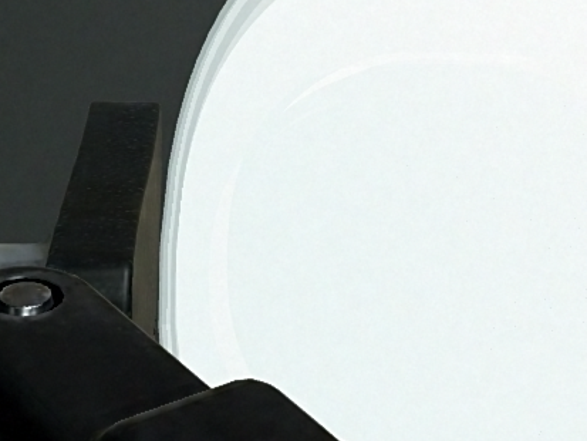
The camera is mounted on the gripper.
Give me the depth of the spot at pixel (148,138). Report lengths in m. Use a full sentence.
The distance from the camera to the spot at pixel (148,138) is 0.15 m.

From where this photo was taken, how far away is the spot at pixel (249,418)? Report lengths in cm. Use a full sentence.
The distance between the lens and the spot at pixel (249,418) is 10 cm.

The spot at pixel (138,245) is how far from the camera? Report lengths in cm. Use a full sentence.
The depth of the spot at pixel (138,245) is 13 cm.

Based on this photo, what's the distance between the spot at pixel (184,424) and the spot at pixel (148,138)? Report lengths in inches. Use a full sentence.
Measured in 3D, the distance from the spot at pixel (184,424) to the spot at pixel (148,138) is 2 in.

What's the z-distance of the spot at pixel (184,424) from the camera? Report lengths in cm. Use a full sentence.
Along the camera's viewing axis, the spot at pixel (184,424) is 9 cm out.

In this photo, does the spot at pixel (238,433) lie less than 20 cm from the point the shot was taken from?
yes

